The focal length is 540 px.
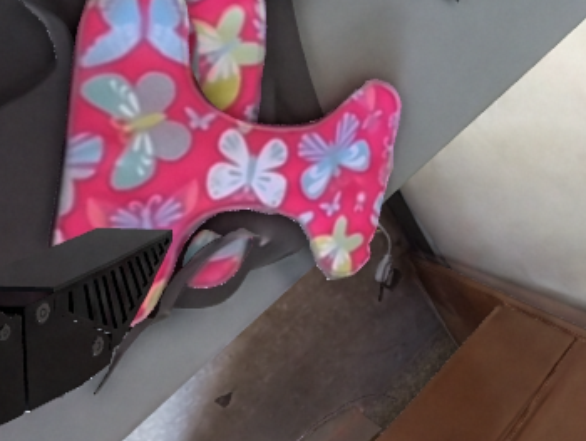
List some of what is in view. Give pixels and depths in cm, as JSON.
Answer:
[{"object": "wooden drawer", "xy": [462, 403], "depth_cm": 77.7}, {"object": "grey offcut", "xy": [15, 148], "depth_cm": 26.5}]

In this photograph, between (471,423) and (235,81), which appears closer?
(235,81)

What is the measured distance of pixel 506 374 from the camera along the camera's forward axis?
2.519 ft

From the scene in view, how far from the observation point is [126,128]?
0.910 ft

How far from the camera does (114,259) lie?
164mm

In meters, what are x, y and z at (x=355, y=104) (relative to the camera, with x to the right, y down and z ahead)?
(0.039, -0.072, 0.325)

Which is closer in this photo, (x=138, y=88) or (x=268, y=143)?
(x=138, y=88)

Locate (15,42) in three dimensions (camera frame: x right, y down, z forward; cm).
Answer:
(-12.3, -8.1, 25.8)

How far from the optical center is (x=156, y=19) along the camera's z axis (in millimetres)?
271

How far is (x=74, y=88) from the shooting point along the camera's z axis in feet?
0.869

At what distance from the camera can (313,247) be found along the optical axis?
33.6cm

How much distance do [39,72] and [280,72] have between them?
0.120m

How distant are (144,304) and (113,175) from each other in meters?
0.069

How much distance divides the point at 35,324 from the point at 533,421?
712 millimetres

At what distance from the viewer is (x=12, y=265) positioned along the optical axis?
15.9 centimetres

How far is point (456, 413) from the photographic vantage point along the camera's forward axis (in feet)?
2.529
